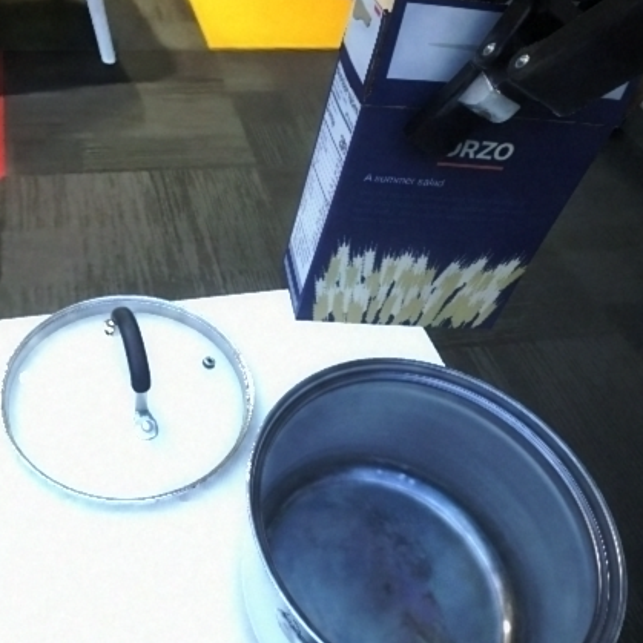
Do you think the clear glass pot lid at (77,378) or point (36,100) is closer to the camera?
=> the clear glass pot lid at (77,378)
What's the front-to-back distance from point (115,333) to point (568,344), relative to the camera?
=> 107.7 cm
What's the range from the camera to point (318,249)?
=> 34.1 cm
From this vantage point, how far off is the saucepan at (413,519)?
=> 46.6 cm
